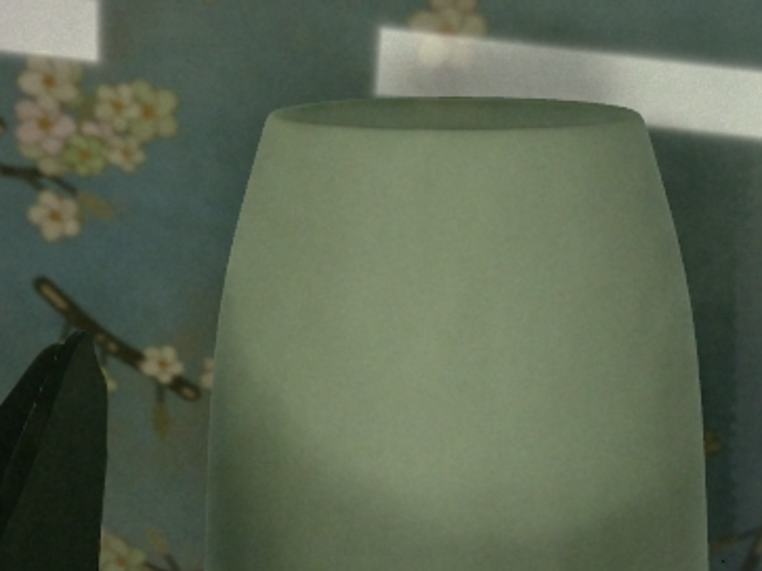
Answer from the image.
Operator: Determine whether the spot at 87,156 is within 0.1 meters of the end-effector fingertips. Reply YES or NO.
Robot: YES
Operator: Are my fingertips within 0.04 meters of the spot at 315,9? Reply YES or NO.
Robot: NO
